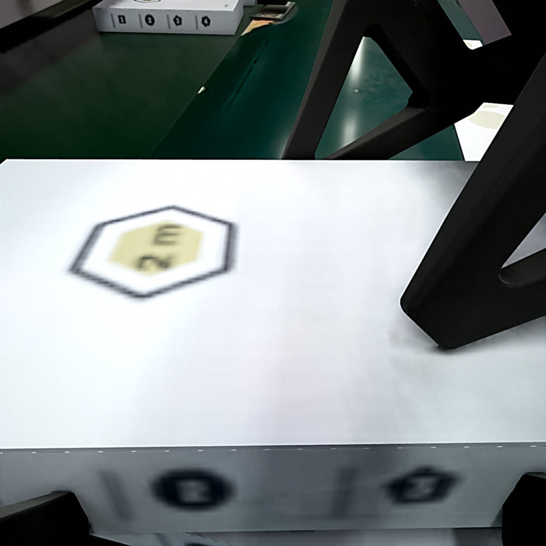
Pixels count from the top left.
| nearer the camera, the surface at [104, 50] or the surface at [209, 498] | the surface at [209, 498] |
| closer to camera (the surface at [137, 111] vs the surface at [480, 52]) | the surface at [480, 52] |
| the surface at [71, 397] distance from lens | 71 millimeters |
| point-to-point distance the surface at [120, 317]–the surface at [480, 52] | 143 millimeters |
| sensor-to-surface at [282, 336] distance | 83 millimeters |
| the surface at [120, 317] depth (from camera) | 87 millimeters |
